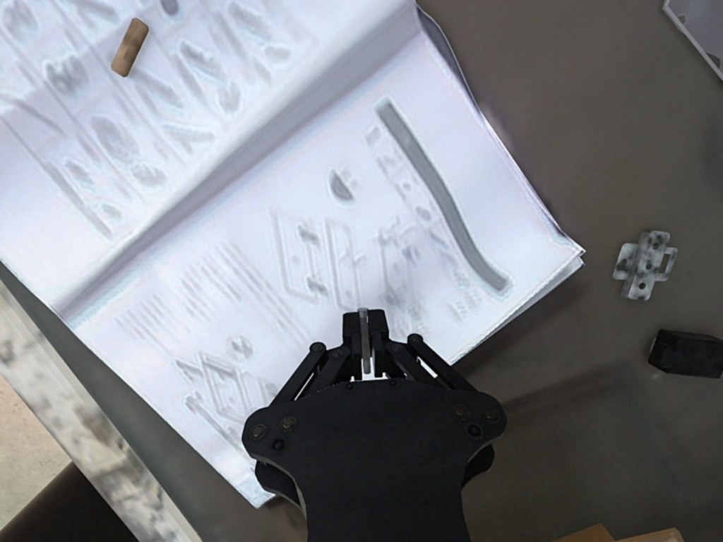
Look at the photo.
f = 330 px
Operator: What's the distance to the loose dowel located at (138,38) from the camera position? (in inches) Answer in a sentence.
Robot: The loose dowel located at (138,38) has a depth from the camera of 6.8 inches.
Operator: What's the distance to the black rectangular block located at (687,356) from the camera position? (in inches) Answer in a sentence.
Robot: The black rectangular block located at (687,356) has a depth from the camera of 8.9 inches.
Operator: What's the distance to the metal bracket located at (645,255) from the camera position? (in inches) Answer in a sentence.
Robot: The metal bracket located at (645,255) has a depth from the camera of 8.7 inches.
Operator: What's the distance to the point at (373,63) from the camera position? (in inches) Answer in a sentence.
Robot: The point at (373,63) has a depth from the camera of 7.4 inches.
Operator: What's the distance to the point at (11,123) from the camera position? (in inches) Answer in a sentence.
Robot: The point at (11,123) has a depth from the camera of 7.3 inches.
